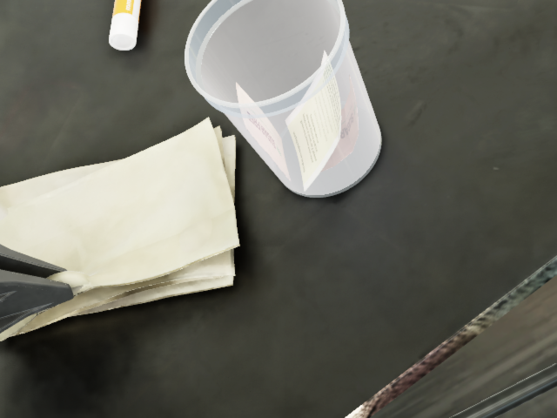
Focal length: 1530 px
| measured distance the beige napkin at pixel x=63, y=230 to the marker at pixel x=120, y=40 | 14 centimetres |
| the spot at pixel x=348, y=199 z-depth | 89 centimetres |
| spatial distance the spot at pixel x=23, y=416 to the spot at pixel x=191, y=288 | 12 centimetres |
